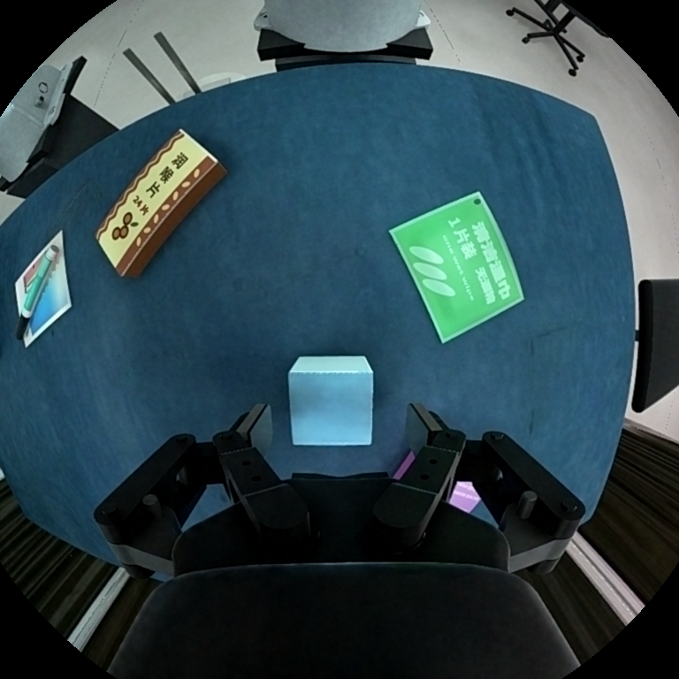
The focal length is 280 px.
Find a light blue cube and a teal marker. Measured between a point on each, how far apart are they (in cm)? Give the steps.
Light blue cube: pixel (335, 403), depth ≈ 16.4 cm
Teal marker: pixel (50, 253), depth ≈ 17.5 cm
Difference in the image plane ≈ 33.6 cm
Depth difference = 17.5 - 16.4 = 1.1 cm
Distance = sqrt(difference in the image plane^2 + depth difference^2) = sqrt(33.6^2 + 1.1^2) = 33.6 cm
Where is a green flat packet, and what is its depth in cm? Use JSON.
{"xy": [469, 267], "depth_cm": 19.6}
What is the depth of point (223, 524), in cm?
5.5
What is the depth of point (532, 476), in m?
0.07
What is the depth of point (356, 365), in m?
0.18
